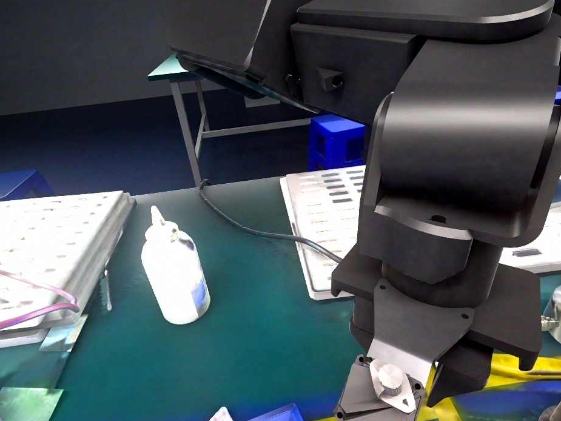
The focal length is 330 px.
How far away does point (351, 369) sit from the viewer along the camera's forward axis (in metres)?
0.13

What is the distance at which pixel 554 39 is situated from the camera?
0.14 meters

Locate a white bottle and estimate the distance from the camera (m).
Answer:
(189,293), 0.302 m

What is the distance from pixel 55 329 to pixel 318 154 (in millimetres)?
1540

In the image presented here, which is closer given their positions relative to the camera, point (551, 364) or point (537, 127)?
point (537, 127)

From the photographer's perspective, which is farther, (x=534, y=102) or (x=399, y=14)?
(x=399, y=14)

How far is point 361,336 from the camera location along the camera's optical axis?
0.20 m

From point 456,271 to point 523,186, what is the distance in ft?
0.15

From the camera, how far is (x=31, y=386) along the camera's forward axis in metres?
0.28

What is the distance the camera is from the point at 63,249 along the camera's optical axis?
14.12 inches

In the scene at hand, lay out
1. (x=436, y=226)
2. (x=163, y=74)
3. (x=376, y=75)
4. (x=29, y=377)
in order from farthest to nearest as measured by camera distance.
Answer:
1. (x=163, y=74)
2. (x=29, y=377)
3. (x=376, y=75)
4. (x=436, y=226)

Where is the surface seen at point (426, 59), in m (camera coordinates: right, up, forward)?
(0.070, 0.072, 0.157)

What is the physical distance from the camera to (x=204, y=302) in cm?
32.2

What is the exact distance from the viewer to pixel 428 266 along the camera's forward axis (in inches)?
5.96

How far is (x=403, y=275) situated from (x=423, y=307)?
18 mm

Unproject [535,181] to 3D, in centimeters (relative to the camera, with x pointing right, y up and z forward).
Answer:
(10.3, 1.2, 13.3)

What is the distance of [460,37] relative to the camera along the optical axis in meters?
0.16

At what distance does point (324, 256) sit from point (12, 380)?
0.30 meters

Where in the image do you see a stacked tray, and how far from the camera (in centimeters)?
[34,338], 30.7 centimeters
